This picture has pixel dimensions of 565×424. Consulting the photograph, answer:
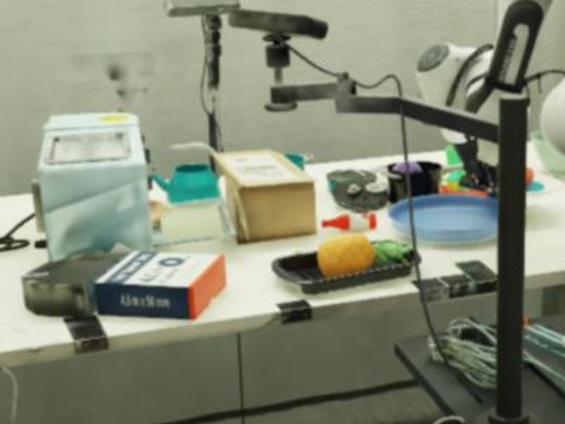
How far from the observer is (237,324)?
1762mm

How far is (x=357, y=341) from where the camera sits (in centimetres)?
312.9

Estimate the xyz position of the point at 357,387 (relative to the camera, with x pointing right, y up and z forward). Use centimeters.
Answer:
(21.7, -50.5, 316.9)

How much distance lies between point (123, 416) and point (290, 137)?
88.1 centimetres

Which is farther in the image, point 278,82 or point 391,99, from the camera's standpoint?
point 278,82

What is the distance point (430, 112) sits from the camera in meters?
1.470

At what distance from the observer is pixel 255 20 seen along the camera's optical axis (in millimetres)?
1694

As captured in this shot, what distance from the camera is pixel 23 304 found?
186.7 cm

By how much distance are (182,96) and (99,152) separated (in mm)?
824

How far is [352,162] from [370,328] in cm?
63.2

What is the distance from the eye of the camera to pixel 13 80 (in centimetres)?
271.9

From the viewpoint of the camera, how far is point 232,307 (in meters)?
1.802

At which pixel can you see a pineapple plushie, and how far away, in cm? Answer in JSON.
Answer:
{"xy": [334, 258], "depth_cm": 186.1}

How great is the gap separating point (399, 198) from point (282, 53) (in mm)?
666

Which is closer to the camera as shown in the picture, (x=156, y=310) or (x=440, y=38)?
(x=156, y=310)

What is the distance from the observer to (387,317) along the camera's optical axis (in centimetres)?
314.0

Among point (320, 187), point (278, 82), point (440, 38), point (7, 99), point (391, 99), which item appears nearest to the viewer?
point (391, 99)

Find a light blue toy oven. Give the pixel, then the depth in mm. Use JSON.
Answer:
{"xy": [113, 202], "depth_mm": 1936}

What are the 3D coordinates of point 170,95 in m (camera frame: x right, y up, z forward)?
(-0.279, 0.292, 2.819)

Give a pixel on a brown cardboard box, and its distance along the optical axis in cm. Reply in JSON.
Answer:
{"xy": [265, 195], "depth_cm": 210.3}
